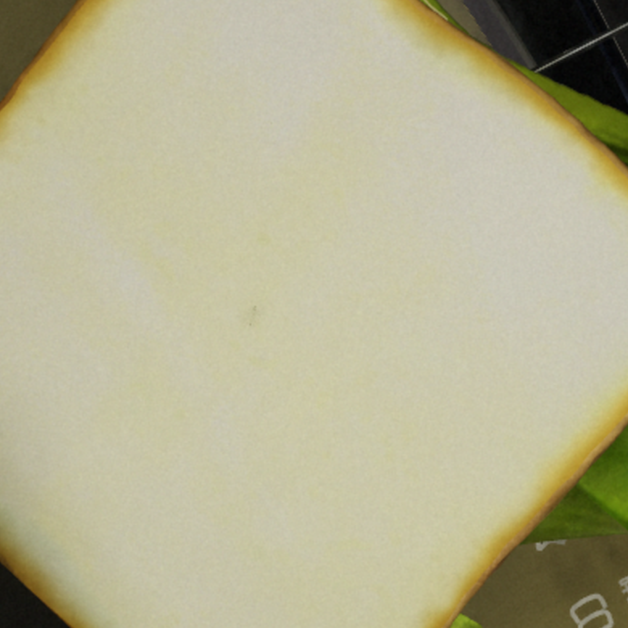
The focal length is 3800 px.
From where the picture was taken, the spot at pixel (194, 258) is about 58.9 centimetres away.
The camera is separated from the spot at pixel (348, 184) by 58.7 centimetres.
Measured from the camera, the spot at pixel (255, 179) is 58.9 centimetres away.
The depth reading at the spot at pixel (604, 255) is 58.4 centimetres.
